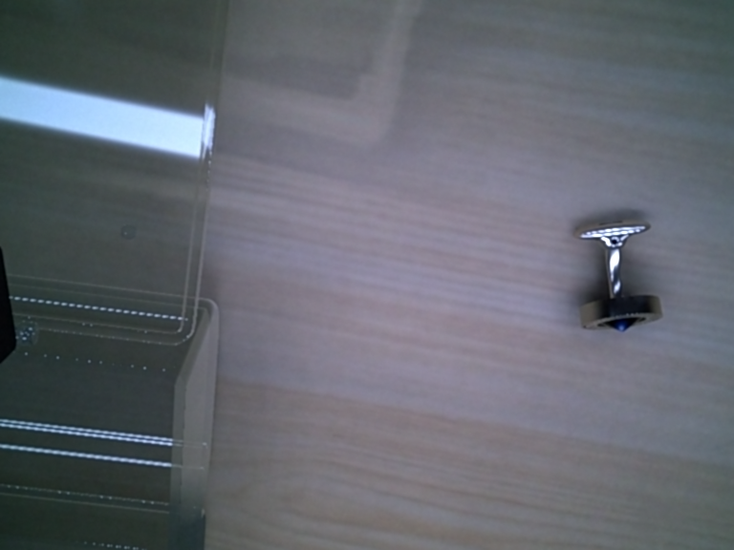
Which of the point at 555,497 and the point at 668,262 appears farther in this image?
the point at 555,497

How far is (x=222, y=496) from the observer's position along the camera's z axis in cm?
21.0

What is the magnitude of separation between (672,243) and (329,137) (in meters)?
0.08

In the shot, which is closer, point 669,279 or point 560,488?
point 669,279

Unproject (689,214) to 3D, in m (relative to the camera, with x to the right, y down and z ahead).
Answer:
(0.072, -0.014, 0.177)

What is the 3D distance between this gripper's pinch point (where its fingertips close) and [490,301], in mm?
108

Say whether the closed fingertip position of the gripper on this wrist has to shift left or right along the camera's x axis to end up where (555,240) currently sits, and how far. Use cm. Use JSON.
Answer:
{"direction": "right", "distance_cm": 4.0}

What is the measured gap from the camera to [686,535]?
213 mm

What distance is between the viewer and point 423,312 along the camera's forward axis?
18.8 centimetres

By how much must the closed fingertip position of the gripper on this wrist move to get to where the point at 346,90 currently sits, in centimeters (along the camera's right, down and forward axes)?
(-0.7, -4.4, 8.6)

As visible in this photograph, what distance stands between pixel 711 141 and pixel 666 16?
0.03m

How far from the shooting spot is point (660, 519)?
21.1cm

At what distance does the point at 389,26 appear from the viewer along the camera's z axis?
0.16 metres

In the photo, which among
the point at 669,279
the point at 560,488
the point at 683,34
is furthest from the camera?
the point at 560,488

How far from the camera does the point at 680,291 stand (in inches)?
7.28

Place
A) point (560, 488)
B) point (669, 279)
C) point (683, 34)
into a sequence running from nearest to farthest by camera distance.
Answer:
point (683, 34)
point (669, 279)
point (560, 488)

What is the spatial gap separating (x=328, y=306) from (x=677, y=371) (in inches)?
3.40

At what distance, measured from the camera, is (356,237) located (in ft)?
0.59

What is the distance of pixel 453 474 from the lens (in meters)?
0.21

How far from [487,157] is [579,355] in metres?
0.06

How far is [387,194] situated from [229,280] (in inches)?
1.66

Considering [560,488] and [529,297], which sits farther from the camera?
[560,488]

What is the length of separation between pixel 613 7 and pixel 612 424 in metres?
0.10

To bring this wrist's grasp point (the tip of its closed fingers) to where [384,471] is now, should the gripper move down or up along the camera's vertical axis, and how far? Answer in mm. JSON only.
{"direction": "down", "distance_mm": 46}

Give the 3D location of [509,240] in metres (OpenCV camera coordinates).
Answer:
(0.032, -0.008, 0.180)

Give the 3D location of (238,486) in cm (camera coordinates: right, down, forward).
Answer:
(-3.4, 5.6, 20.8)

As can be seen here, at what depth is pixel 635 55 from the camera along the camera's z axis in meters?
0.16
